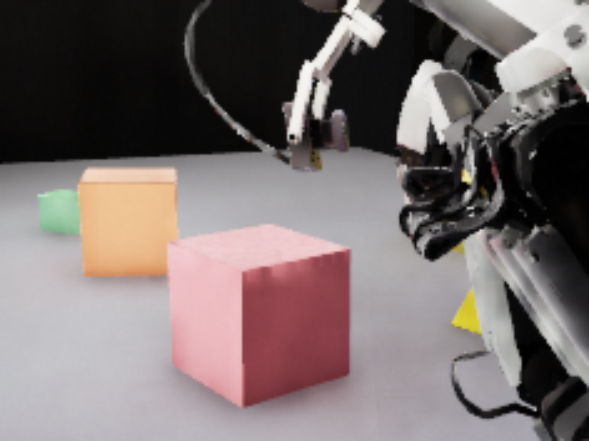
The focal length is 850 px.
how far away is the red cube block at (228, 337) from the orange cube block at (123, 237)
In millimeters, please.
199

Depth reading at the orange cube block at (123, 237) (millimeters)?
524

What is the depth value of the red cube block at (228, 337) (millimeters)?
346

Need depth of point (158, 265) from the camera. In millimeters, please.
531

